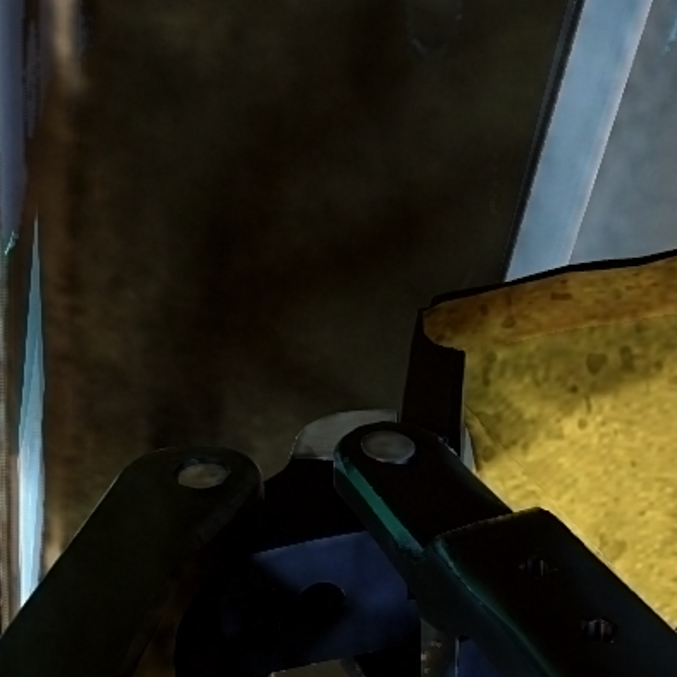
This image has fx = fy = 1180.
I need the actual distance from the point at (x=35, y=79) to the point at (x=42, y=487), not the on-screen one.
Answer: 92 millimeters.
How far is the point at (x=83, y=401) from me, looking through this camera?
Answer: 231 millimeters.
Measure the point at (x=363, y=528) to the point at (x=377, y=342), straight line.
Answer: 95 millimeters.
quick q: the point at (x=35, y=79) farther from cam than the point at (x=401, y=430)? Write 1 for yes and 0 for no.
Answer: 1
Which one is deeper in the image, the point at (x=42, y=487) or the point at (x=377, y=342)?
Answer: The point at (x=42, y=487).
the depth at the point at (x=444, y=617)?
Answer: 100 millimeters.
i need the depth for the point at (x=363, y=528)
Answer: 119 millimeters.
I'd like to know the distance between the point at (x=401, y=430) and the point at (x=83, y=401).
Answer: 119 millimeters.
